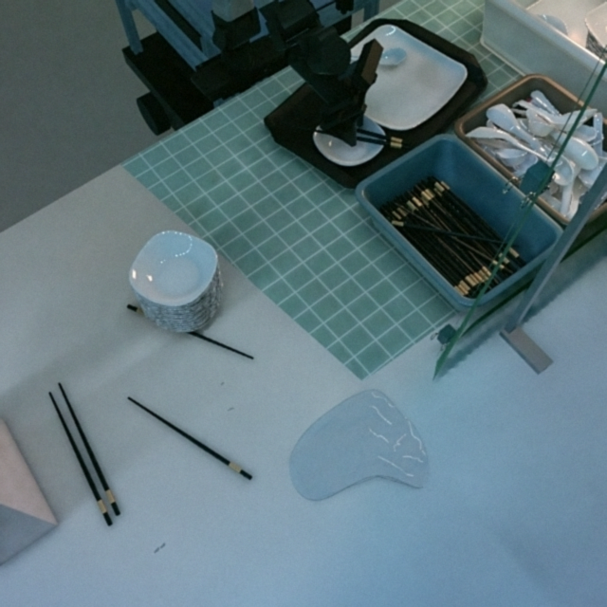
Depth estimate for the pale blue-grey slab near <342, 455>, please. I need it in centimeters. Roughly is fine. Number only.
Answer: 95
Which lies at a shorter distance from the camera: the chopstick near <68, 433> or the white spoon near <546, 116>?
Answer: chopstick
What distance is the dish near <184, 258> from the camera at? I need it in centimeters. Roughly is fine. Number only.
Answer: 101
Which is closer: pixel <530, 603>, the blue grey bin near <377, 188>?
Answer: pixel <530, 603>
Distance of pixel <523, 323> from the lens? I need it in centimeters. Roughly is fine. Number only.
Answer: 106
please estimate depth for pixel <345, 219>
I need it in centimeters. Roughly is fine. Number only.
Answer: 116
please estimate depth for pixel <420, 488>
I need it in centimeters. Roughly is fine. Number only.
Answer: 94
